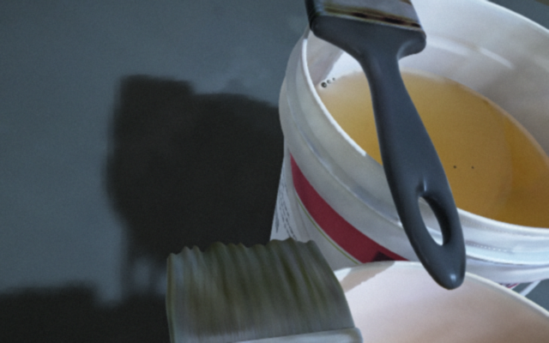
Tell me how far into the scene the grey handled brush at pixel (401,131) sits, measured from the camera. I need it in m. I'd say 0.207 meters.
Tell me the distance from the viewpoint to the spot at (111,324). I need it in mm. Depth: 333 millimeters.
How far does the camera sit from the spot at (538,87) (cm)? 32.0 centimeters.
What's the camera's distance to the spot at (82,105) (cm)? That's 44.9 centimeters.
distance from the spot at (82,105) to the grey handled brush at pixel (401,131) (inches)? It comes to 12.9 inches.
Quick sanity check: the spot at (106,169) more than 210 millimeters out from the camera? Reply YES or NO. YES.
